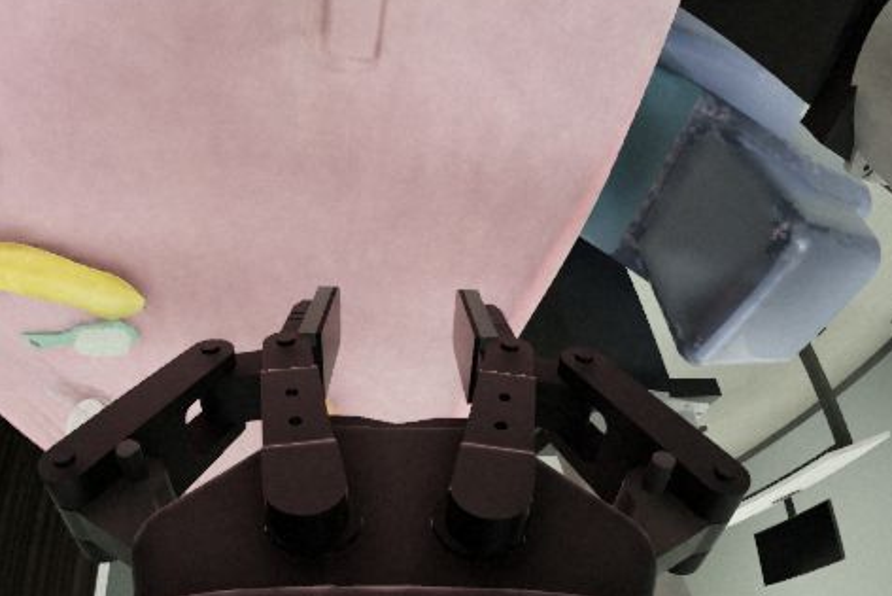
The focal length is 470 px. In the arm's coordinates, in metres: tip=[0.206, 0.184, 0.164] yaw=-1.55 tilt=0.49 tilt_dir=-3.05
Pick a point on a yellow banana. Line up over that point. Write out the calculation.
Yellow banana: at (87, 290)
Where the gripper would land: (391, 120)
Offset right in the picture: about -0.227 m
Offset up in the picture: about -0.107 m
Picture right, in the arm's axes = (cos(yaw), sin(yaw)) = (cos(-1.55), sin(-1.55)) = (0.021, -1.000)
Picture up, in the arm's axes = (-sin(yaw), cos(yaw)) = (1.000, 0.021)
Move = offset right * picture right + offset up * picture up = -0.227 * (0.021, -1.000) + (-0.107) * (1.000, 0.021) = (-0.112, 0.225) m
Target = tip + move = (0.206, 0.184) + (-0.112, 0.225) = (0.094, 0.409) m
Length of the move = sqrt((-0.112)^2 + 0.225^2) = 0.251 m
Already lined up (within 0.02 m)? 0.251 >= 0.02, so no
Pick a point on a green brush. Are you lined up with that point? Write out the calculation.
Green brush: at (123, 335)
Where the gripper would land: (391, 120)
Offset right in the picture: about -0.242 m
Offset up in the picture: about -0.192 m
Picture right, in the arm's axes = (cos(yaw), sin(yaw)) = (cos(-1.55), sin(-1.55)) = (0.021, -1.000)
Picture up, in the arm's axes = (-sin(yaw), cos(yaw)) = (1.000, 0.021)
Move = offset right * picture right + offset up * picture up = -0.242 * (0.021, -1.000) + (-0.192) * (1.000, 0.021) = (-0.197, 0.238) m
Target = tip + move = (0.206, 0.184) + (-0.197, 0.238) = (0.009, 0.422) m
Length of the move = sqrt((-0.197)^2 + 0.238^2) = 0.309 m
Lined up (within 0.02 m)? 0.309 >= 0.02, so no
